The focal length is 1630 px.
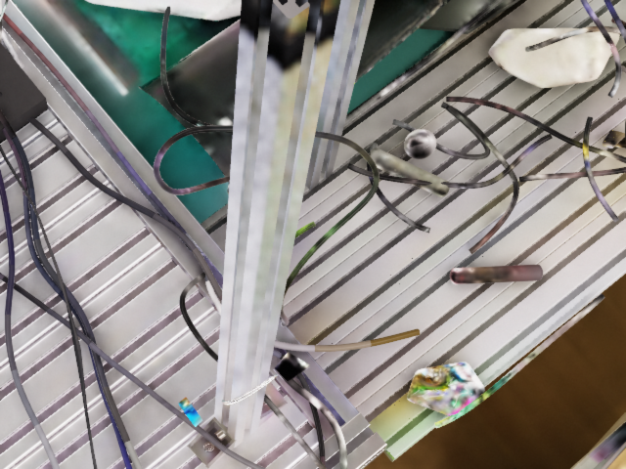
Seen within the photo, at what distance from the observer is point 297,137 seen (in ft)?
2.659

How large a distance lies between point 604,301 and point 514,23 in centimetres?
75.0

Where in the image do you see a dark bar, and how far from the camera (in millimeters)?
(532, 273), 1579 millimeters

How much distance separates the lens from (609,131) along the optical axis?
1636 millimetres

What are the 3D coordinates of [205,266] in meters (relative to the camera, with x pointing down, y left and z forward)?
(0.029, 0.099, 1.514)

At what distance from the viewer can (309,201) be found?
1602 mm

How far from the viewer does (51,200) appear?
5.081 feet

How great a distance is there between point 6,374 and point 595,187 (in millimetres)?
588

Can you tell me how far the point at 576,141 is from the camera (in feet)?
5.250

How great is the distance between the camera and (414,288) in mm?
1582

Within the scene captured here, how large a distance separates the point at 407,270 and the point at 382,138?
14.0 centimetres

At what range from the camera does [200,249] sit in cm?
154.6

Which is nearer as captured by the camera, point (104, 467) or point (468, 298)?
point (104, 467)

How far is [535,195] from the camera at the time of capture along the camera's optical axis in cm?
162.1

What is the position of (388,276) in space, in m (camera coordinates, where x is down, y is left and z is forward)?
(0.040, -0.074, 1.585)

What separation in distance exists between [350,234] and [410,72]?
0.177 metres

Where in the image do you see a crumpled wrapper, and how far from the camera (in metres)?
(466,388), 1.533 metres

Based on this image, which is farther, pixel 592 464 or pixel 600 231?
pixel 592 464

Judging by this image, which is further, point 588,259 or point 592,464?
point 592,464
